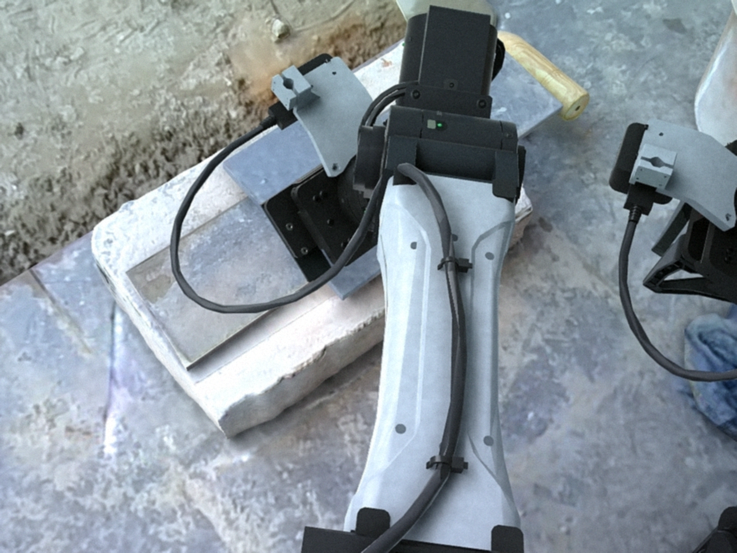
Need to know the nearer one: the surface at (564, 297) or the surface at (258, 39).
the surface at (564, 297)
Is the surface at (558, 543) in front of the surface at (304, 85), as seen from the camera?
no
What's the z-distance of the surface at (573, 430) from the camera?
approximately 70.6 cm
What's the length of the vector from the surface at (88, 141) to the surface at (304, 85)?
approximately 43.2 cm
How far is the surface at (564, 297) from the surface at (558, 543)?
approximately 21.9 cm
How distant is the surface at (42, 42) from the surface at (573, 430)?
approximately 71.1 cm
